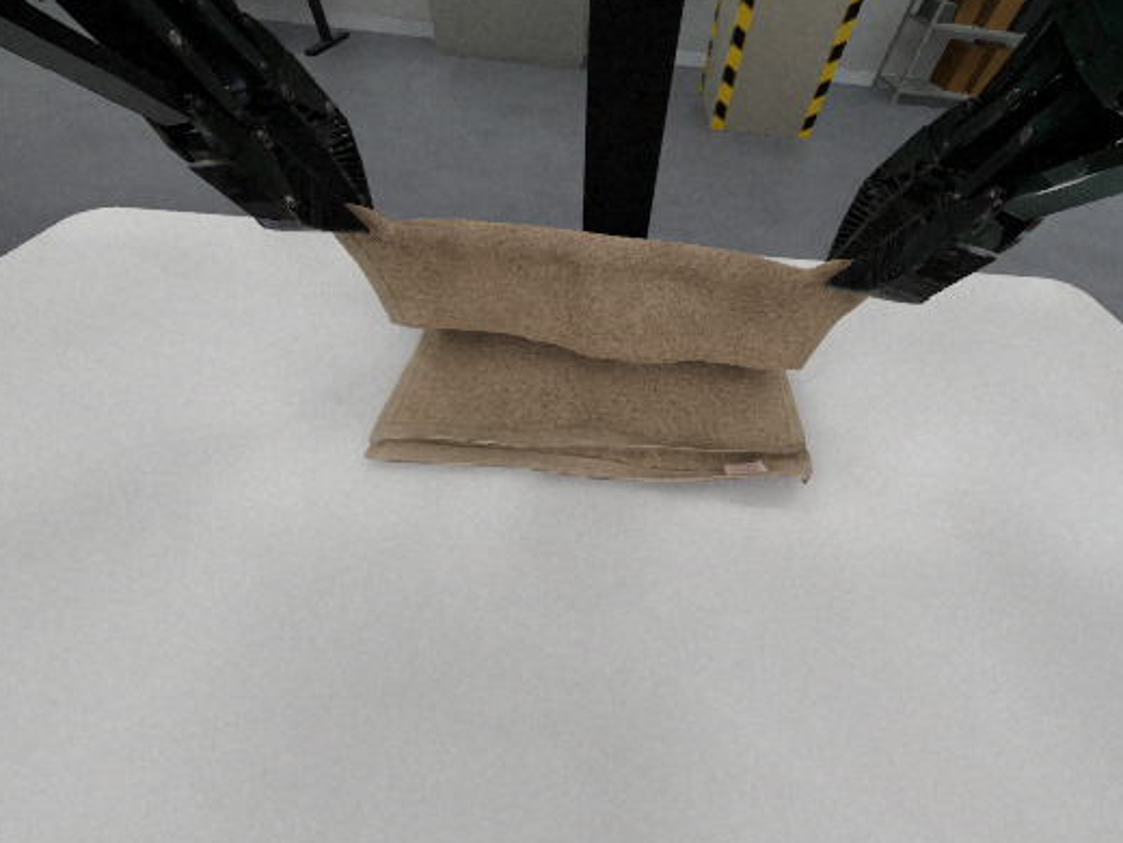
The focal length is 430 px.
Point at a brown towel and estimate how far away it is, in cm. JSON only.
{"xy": [702, 377], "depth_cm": 36.4}
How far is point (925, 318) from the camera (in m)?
0.470
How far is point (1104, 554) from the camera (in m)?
0.306
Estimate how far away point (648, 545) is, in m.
0.284
